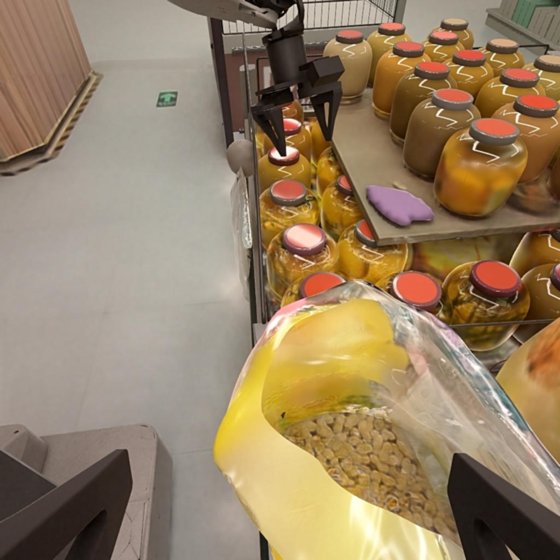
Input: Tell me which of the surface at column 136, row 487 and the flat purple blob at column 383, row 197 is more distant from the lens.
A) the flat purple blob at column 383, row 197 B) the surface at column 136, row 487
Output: B
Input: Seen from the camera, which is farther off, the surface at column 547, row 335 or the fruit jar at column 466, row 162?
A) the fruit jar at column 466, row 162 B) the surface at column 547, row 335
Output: A
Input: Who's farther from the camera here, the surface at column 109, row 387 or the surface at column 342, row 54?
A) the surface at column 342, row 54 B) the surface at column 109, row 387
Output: B
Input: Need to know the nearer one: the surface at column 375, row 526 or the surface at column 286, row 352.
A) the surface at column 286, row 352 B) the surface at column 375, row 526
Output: B
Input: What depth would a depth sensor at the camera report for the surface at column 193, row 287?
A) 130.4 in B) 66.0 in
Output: B
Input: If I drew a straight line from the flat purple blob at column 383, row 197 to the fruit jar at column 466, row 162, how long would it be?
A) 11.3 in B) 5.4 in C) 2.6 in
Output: B
